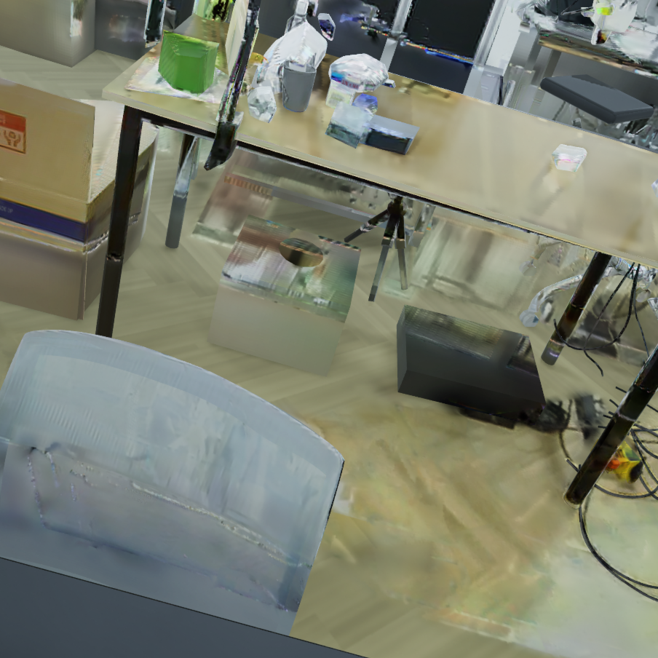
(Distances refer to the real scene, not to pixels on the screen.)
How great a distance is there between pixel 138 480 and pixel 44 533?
18.4 cm

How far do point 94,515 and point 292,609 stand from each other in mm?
303

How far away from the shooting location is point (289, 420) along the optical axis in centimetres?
98.8

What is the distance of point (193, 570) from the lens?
1067 millimetres

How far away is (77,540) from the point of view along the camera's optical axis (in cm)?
110.4

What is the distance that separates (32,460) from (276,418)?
1.133ft

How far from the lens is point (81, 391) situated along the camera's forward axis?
103.2 cm

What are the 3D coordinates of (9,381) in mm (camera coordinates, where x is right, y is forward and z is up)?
(-423, 1032, -70)

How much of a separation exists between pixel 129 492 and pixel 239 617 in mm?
225

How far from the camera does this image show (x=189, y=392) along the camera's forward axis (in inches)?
39.87

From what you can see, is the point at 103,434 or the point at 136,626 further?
the point at 103,434

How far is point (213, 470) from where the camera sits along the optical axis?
1016 millimetres

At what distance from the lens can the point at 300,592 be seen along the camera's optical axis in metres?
0.995

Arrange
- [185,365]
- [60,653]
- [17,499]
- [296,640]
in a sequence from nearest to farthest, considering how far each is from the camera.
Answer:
[60,653]
[296,640]
[185,365]
[17,499]

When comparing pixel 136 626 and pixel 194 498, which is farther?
pixel 194 498

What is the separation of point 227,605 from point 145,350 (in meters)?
0.364

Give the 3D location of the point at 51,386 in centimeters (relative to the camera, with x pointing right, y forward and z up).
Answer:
(-36.8, 103.3, -7.6)

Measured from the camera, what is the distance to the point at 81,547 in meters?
1.109

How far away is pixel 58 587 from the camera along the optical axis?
2.627 feet

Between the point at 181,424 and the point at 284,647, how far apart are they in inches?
12.76

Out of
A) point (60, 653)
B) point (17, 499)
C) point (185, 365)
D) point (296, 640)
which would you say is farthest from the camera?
point (17, 499)

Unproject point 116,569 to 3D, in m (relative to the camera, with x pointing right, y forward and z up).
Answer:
(-0.302, 1.114, -0.342)

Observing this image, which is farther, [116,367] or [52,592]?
[116,367]
